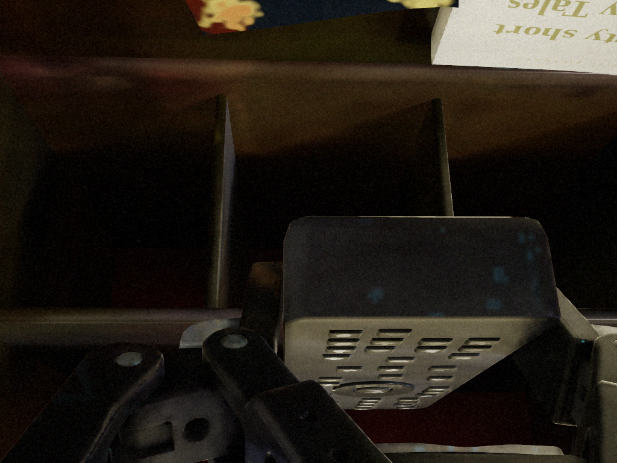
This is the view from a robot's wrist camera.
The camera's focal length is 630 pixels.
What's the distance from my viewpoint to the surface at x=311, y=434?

88mm

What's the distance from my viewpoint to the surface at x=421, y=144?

385mm

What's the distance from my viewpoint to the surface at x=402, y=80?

342mm

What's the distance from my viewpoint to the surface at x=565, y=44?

290mm

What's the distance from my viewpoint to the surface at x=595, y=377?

112mm

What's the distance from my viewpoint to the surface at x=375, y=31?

314mm

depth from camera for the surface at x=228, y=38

318mm

